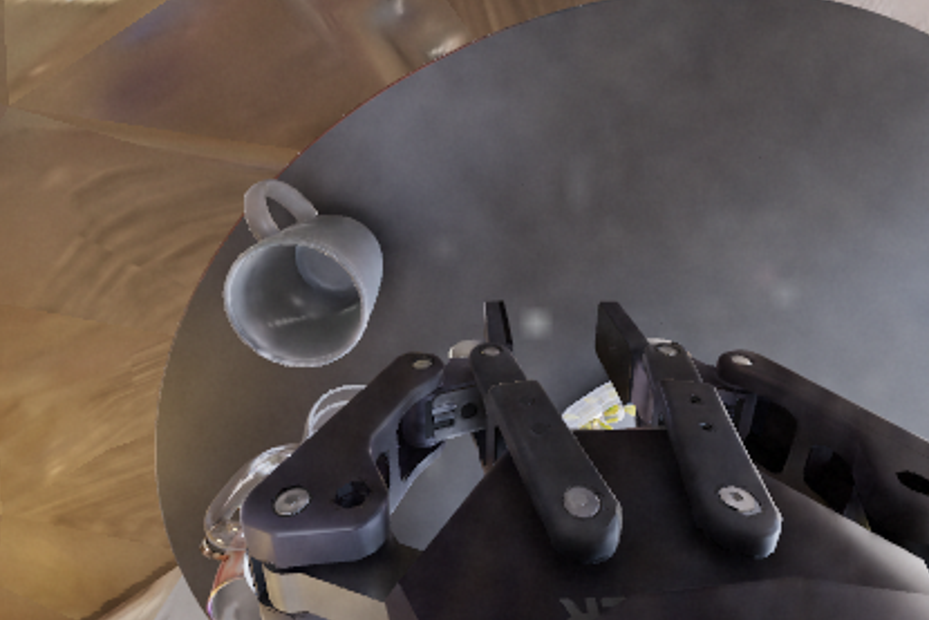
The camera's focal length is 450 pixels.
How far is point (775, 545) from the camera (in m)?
0.069
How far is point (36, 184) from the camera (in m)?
1.055
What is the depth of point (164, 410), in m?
0.433
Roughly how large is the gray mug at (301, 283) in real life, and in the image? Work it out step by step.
True size ≈ 10.7 cm
Edges: (281, 364), (318, 215)
Size in the image = √((318 - 281)² + (364 - 215)²) = 154 px
